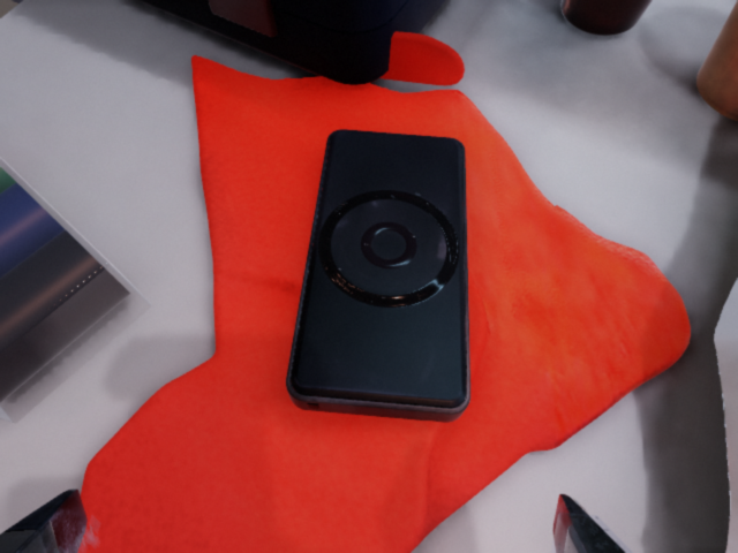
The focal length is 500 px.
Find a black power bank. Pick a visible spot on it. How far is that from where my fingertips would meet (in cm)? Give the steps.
Where the fingertips would meet: pixel (324, 512), depth ≈ 10.2 cm
Black power bank: pixel (394, 301), depth ≈ 20.4 cm
Forward = object depth − fingertip depth = 20.4 − 10.2 = 10.2 cm
Right of the fingertips ≈ 2.0 cm
Down from the fingertips ≈ -3.8 cm
Distance = √(forward² + right² + down²) = √(10.2² + 2.0² + (-3.8)²) = 11.1 cm
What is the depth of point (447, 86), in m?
0.297
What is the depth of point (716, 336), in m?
0.176
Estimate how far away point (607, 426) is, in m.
0.206
